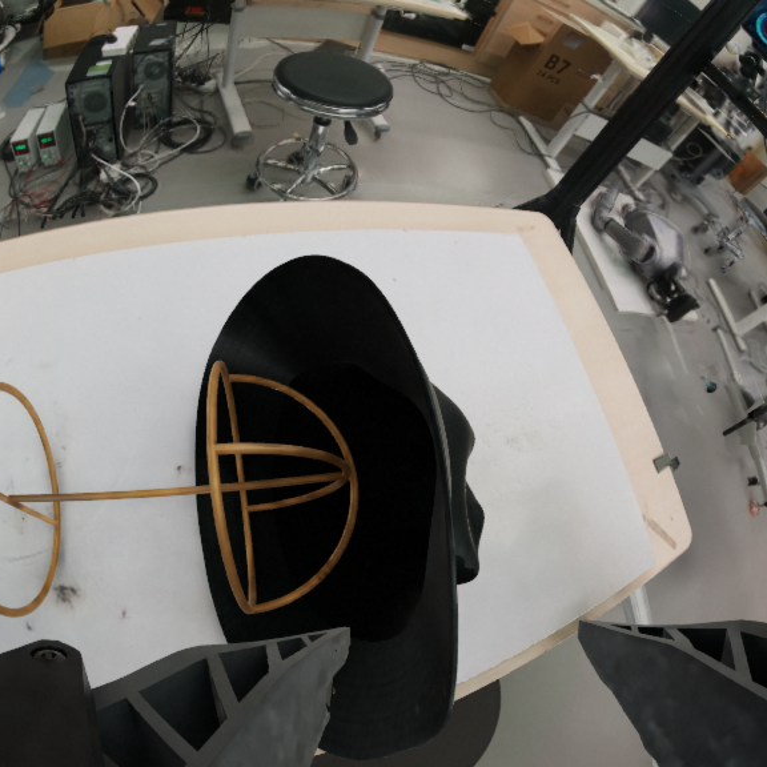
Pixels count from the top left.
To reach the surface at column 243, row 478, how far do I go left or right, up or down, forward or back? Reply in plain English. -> Looks like 160mm to the left, 13mm up and 247mm forward.
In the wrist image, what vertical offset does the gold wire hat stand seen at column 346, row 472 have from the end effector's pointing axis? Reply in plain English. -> Nudge it 27mm up.
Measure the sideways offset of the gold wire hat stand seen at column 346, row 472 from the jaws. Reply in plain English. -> Should be 59mm to the left.
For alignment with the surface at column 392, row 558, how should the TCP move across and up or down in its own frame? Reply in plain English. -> To line the gripper up with the surface at column 392, row 558 in its own frame, it should move 36mm to the left and 47mm down.
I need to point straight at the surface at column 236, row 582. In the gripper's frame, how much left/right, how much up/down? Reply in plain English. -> Aligning the claw with the surface at column 236, row 582 in the gripper frame takes 104mm to the left and 29mm down.
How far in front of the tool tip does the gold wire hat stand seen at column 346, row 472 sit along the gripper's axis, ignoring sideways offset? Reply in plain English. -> I'd say 180mm.
